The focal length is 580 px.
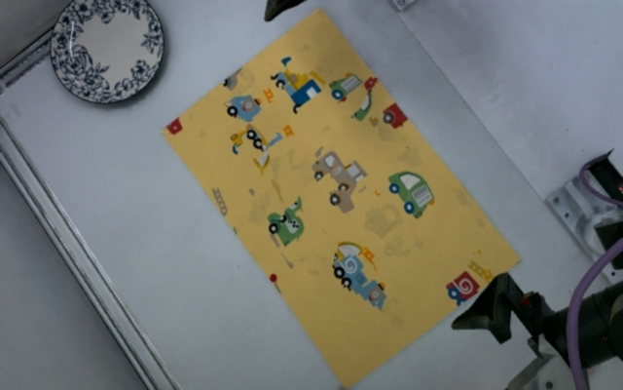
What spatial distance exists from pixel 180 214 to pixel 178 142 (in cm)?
12.9

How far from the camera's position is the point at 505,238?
3.195ft

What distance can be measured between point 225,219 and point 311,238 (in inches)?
6.20

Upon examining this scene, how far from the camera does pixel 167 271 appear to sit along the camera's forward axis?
40.79 inches

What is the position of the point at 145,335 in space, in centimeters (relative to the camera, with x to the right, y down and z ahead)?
(-30.1, 25.5, 104.7)

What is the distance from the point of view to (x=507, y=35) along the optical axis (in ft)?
3.251

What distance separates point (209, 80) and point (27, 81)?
353mm

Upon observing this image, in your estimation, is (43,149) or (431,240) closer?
(431,240)

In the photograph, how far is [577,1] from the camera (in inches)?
38.63

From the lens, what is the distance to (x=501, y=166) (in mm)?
981

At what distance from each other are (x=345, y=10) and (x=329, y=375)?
64.1cm

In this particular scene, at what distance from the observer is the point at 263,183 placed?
1024 mm

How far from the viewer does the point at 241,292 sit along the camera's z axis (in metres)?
1.019

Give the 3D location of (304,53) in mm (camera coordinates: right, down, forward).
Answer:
(-13, -253, 1030)

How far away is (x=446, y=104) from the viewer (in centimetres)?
99.8

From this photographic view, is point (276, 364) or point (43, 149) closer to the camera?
point (276, 364)
